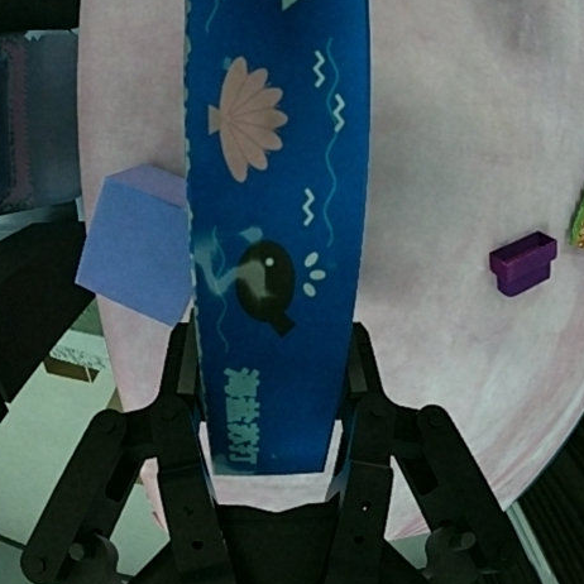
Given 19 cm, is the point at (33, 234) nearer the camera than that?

nope

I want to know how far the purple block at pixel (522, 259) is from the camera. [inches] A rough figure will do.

10

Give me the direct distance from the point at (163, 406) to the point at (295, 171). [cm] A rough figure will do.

7

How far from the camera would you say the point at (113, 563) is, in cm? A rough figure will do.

7

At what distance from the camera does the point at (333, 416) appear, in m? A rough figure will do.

0.11

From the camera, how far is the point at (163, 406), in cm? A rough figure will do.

9

